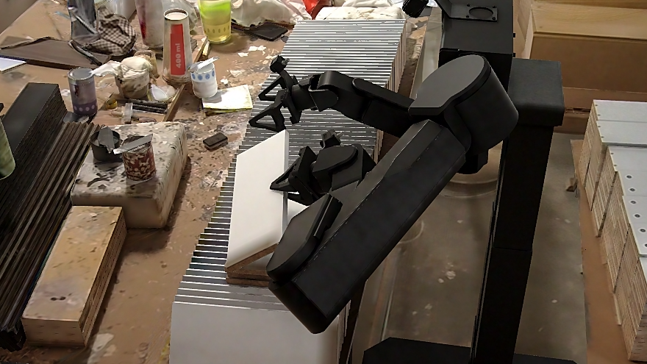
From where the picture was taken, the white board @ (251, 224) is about 1.50 m away.
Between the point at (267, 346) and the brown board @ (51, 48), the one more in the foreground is the point at (267, 346).
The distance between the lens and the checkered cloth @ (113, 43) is 2.46 m.
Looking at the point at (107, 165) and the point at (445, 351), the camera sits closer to the point at (107, 165).
